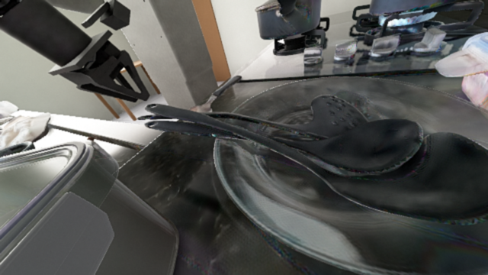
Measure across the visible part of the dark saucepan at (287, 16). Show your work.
Actual size ≈ 15.3 cm
Edge pixels: (257, 23), (320, 10)
Size in the image = sqrt((320 - 257)^2 + (23 - 10)^2) = 64 px
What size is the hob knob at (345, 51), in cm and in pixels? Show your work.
Actual size ≈ 3.4 cm
Edge pixels: (345, 42), (345, 60)
Size in the image = 60 - 42 = 18 px
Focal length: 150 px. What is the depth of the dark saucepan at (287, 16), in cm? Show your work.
Depth = focal length * actual size / size in the image = 150 * 15.3 / 64 = 35.9 cm
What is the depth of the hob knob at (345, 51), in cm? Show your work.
Depth = focal length * actual size / size in the image = 150 * 3.4 / 18 = 28.3 cm
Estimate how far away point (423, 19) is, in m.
0.302
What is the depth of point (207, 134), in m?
0.156
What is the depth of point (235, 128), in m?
0.148
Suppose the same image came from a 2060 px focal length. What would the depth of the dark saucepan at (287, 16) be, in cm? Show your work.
Depth = focal length * actual size / size in the image = 2060 * 15.3 / 64 = 492.5 cm
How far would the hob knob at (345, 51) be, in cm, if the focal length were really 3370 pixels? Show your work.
Depth = focal length * actual size / size in the image = 3370 * 3.4 / 18 = 636.6 cm
